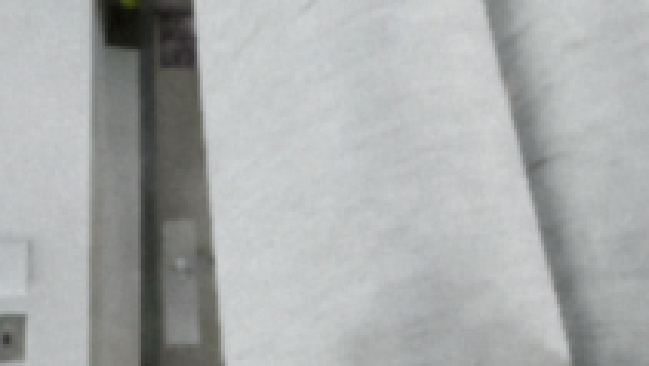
Order point <604, 247> and point <173, 155> by distance to the camera: which is closest?

point <604, 247>

Point <355, 349> to point <201, 189>, how far?

1.75 metres

Please tell me the depth of point <16, 176> as seen from the camera.

1.35 metres

How much distance separates the camera from point <355, 349>?

0.17 metres

Looking at this photo, would you say point <213, 296> is nearer to the camera than point <573, 192>? Reply YES or NO.

NO

What's the distance from my viewpoint to point <201, 189>?

1.87 metres

Estimate how far point <173, 155> lies from point <16, 176> in the physical scene.

0.59 metres

